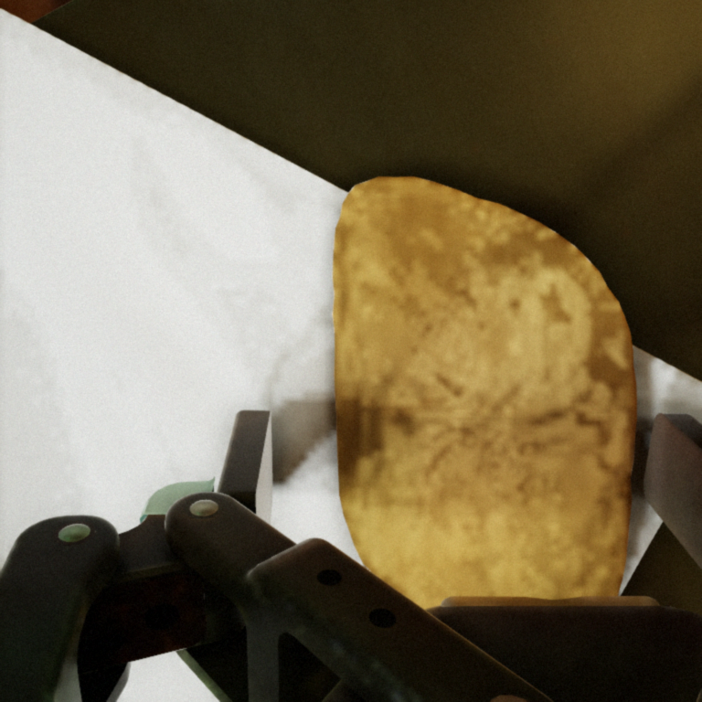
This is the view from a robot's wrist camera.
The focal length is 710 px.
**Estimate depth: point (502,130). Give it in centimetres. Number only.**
15.4

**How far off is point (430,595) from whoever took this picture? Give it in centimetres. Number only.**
15.8

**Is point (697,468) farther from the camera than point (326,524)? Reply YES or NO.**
NO

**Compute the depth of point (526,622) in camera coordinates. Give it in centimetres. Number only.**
9.2

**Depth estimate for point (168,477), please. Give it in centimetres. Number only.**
15.9

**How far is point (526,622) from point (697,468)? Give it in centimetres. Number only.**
6.6

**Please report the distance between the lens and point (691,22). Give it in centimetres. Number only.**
15.3

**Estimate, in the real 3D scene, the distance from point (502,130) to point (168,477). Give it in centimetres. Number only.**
10.6

